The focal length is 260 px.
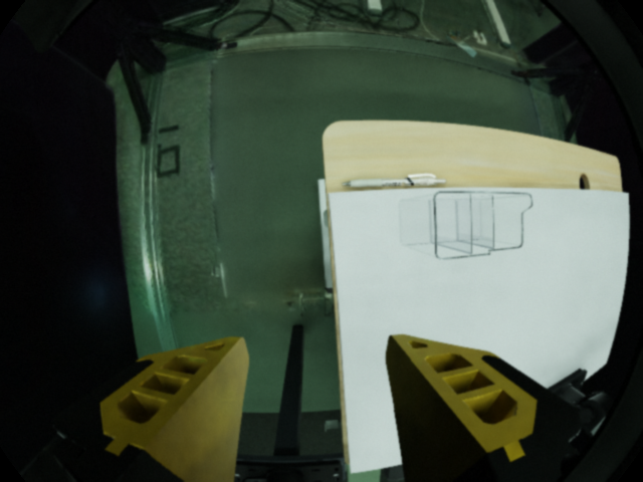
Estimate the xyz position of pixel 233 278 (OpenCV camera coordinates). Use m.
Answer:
(-0.339, 0.145, 0.968)

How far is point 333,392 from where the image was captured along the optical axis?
3.361 feet

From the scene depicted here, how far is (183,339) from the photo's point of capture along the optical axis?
0.985 meters

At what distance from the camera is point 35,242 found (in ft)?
1.510

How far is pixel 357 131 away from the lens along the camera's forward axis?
321 millimetres

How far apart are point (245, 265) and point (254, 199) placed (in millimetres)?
252

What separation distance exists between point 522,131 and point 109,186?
1927 mm

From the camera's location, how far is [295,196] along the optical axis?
0.950 meters

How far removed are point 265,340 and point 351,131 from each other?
2.973ft

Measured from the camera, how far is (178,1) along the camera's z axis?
697 millimetres

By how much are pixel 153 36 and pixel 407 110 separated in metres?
1.058

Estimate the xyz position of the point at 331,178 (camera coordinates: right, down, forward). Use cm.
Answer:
(1.2, -7.9, 32.6)

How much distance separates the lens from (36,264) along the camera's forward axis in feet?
1.488

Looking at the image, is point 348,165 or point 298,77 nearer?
point 348,165

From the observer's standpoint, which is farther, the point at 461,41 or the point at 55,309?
the point at 461,41

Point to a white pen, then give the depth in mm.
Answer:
[408,182], 320 mm

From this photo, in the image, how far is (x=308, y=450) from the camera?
1056mm

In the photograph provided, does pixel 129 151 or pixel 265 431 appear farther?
pixel 265 431
